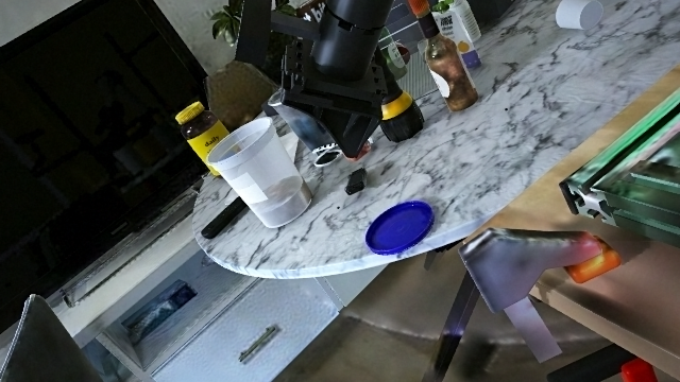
1. Please estimate how far the red capped bottle @ 460,86 lies from the translucent plastic tub @ 283,196. Round it.
about 0.3m
2. Roughly how much farther back than the red capped bottle @ 460,86 is the spot at pixel 56,40? Round it.
about 0.6m
3. Looking at this photo, what's the depth of the black remote @ 233,208? Round it.
about 0.9m
4. Find which of the blue lid @ 410,222 and the spot at pixel 65,36 lies farther from the camera.
the spot at pixel 65,36
5. How much extra depth does the spot at pixel 91,254 have over the translucent plastic tub @ 283,196? Round it.
about 0.7m
6. Can you tell if the spot at pixel 152,44 is more than 0.7m away from the camera?
yes
